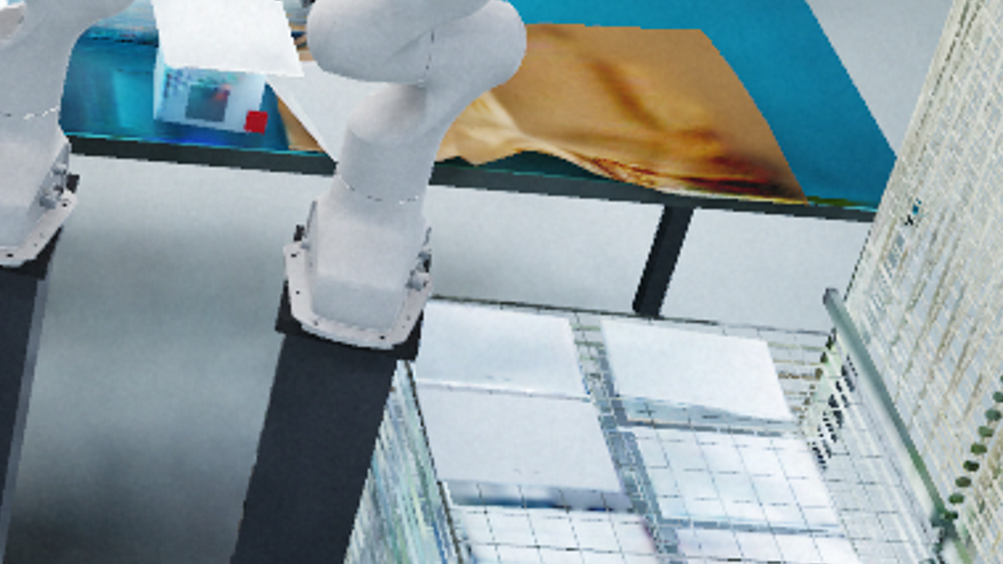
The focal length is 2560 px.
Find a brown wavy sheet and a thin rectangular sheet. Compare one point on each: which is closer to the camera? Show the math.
Brown wavy sheet: at (644, 96), depth ≈ 367.3 cm
Thin rectangular sheet: at (226, 14), depth ≈ 329.8 cm
Comparison: 329.8 < 367.3
Closer to the camera: thin rectangular sheet
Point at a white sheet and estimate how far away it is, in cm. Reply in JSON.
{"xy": [549, 361], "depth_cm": 337.3}
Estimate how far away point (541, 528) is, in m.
3.133
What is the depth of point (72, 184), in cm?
310.9
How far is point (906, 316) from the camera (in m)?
3.383
